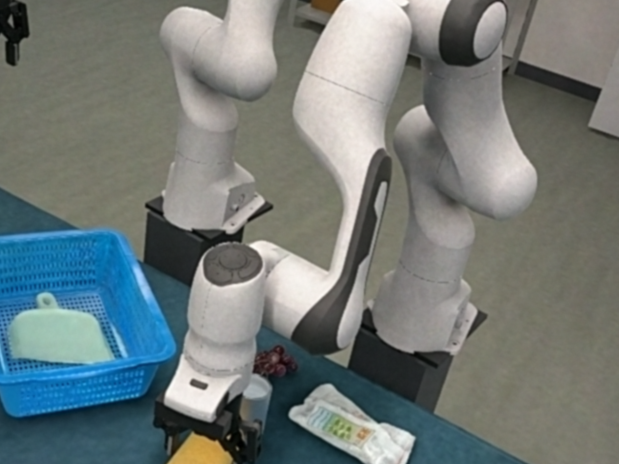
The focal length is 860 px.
Q1. What's the distance to the light green dustpan at (69,345) from the camera position, in meters? Number only.
A1. 1.30

Q2. Is point (219,214) or is the blue basket at (133,302) the farther one from the camera?
A2. point (219,214)

Q3. How far is point (155,356) away from the white snack packet at (385,450), in meters? Number only.
A3. 0.35

Q4. Of point (372,22) and the white snack packet at (385,450), which one is farther from the camera?
A4. white snack packet at (385,450)

